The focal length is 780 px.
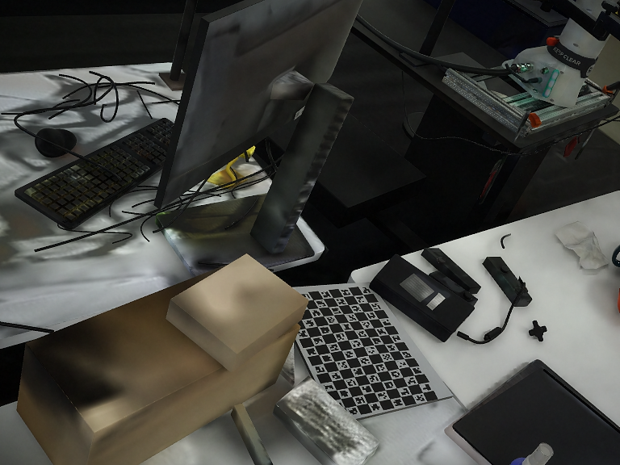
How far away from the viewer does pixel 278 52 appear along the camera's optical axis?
3.949 ft

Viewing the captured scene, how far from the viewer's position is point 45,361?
991 mm

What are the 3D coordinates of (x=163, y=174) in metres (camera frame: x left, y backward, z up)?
(0.219, -1.168, 0.086)

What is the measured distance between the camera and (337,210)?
2.467 m

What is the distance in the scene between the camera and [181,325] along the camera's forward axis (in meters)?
1.101

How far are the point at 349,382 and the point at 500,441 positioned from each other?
10.45 inches

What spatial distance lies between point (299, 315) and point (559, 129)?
46.01 inches

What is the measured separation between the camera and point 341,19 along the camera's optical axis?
54.56 inches

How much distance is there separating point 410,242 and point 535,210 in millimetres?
1205

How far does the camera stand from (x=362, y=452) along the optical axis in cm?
117.4

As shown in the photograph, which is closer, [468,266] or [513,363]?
[513,363]

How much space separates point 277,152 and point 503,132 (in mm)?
881

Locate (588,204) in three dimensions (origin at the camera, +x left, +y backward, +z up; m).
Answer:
(-0.739, -2.073, 0.074)

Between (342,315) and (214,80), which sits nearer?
(214,80)

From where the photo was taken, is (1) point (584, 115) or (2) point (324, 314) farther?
(1) point (584, 115)

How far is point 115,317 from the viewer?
3.570 feet

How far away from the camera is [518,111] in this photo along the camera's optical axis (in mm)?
1958
